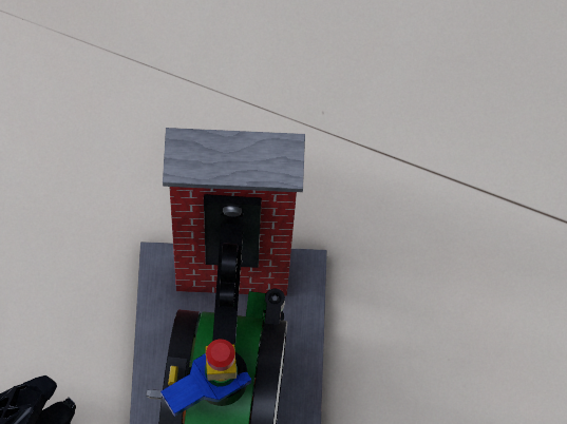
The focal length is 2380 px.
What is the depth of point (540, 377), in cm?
142.5
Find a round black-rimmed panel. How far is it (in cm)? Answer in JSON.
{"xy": [265, 403], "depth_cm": 126.3}
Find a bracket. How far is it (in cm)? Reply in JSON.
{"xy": [230, 232], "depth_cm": 127.1}
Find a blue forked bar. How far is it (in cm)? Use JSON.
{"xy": [195, 388], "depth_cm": 123.2}
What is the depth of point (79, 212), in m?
1.45
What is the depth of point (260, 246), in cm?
132.8
